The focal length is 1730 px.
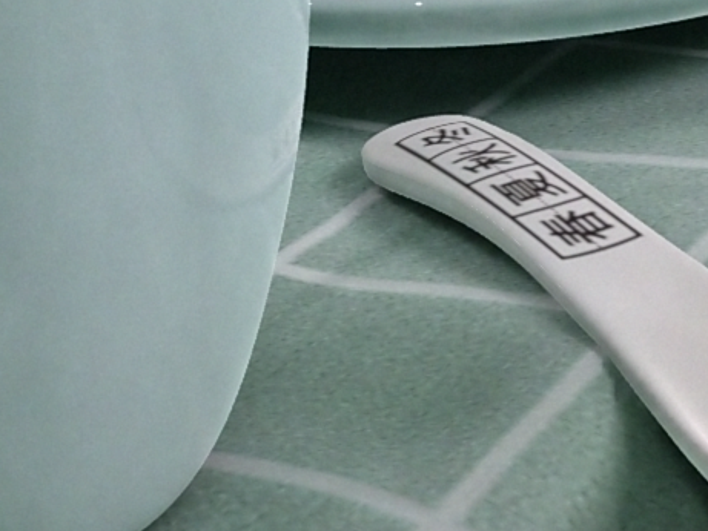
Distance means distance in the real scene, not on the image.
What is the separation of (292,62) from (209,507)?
0.044 m

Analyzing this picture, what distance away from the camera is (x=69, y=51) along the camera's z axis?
117mm

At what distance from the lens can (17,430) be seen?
0.134m

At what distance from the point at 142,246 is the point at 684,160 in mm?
104

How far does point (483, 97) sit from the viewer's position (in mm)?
245

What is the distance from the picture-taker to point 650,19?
0.745 feet

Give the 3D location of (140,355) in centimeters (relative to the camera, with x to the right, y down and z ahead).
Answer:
(-1.7, 0.7, 13.6)

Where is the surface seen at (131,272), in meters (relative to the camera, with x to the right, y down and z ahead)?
(-0.017, 0.001, 0.130)

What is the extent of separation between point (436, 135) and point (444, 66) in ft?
0.139

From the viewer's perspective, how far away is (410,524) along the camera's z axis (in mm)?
152

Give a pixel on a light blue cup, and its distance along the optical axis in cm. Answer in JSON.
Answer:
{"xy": [42, 26], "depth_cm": 11.5}

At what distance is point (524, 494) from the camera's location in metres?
0.156

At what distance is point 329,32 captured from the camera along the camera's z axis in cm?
22.7

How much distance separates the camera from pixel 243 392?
0.181 meters
